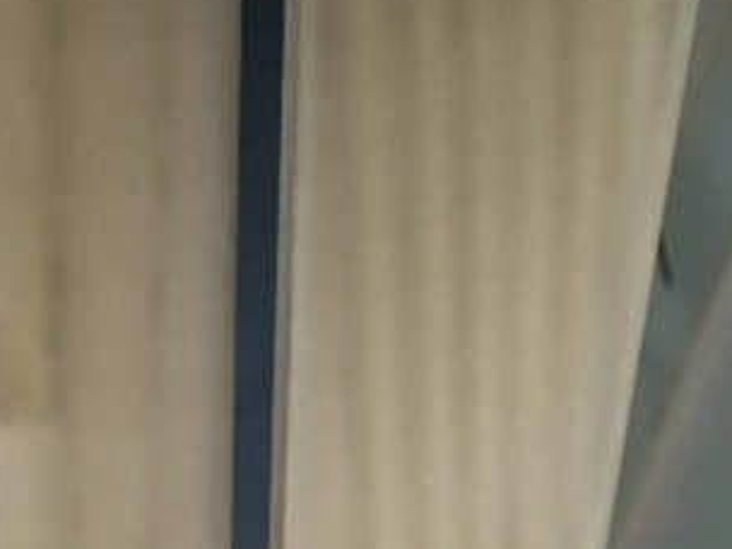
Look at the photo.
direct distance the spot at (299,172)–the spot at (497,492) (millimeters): 71
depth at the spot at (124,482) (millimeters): 292
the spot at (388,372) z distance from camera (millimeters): 232
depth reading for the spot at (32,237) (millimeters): 259
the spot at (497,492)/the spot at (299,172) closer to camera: spot at (299,172)
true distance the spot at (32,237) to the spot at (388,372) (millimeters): 67
